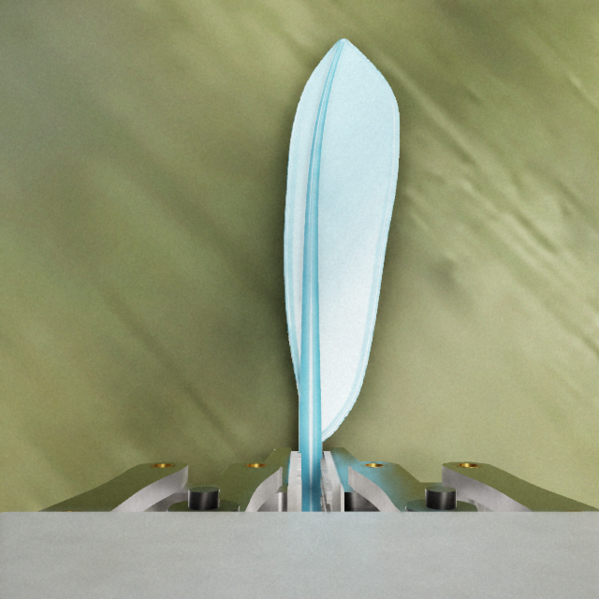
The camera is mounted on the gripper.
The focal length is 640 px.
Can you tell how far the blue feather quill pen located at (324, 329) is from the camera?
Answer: about 0.200 metres
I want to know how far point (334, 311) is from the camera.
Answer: about 0.201 metres
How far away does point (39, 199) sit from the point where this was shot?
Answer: about 0.229 metres
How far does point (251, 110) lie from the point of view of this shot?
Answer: about 0.233 metres
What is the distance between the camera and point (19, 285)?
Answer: about 0.224 metres
